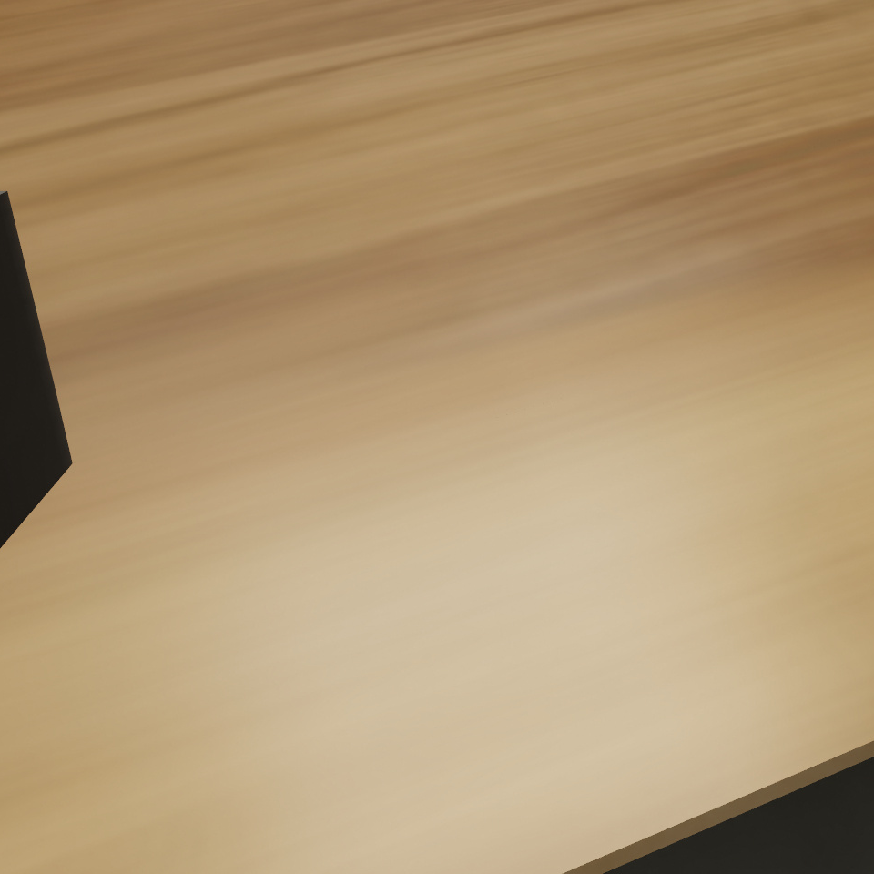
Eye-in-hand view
offset from gripper axis to pixel <767, 363>: Right: 7.7 cm, down: 7.8 cm
lateral move to align with pixel <625, 62>: Right: 4.4 cm
pixel <233, 105> depth along approach from fingertips: 26.8 cm
sideways alignment to pixel <233, 105>: Left: 9.7 cm
gripper advance to level with pixel <767, 363>: 17.9 cm
pixel <625, 62> distance from viewpoint: 36.4 cm
